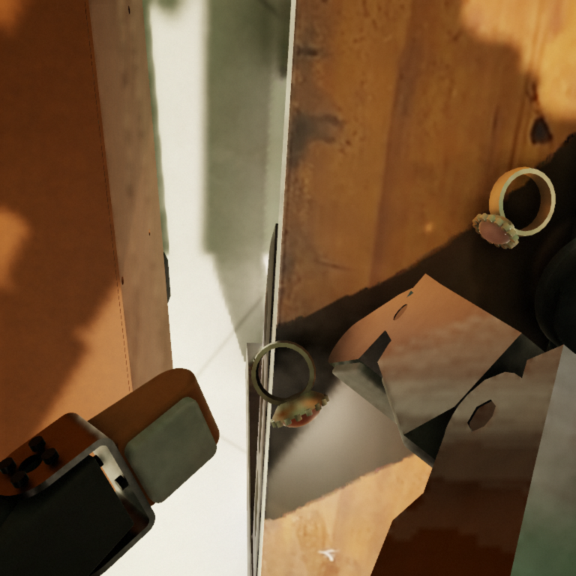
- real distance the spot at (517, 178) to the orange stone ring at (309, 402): 9.8 cm
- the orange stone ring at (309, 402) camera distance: 18.7 cm
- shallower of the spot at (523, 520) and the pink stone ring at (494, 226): the spot at (523, 520)
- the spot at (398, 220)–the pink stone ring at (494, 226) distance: 3.0 cm
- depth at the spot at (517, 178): 18.8 cm
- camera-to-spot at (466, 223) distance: 19.2 cm
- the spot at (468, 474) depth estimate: 7.1 cm
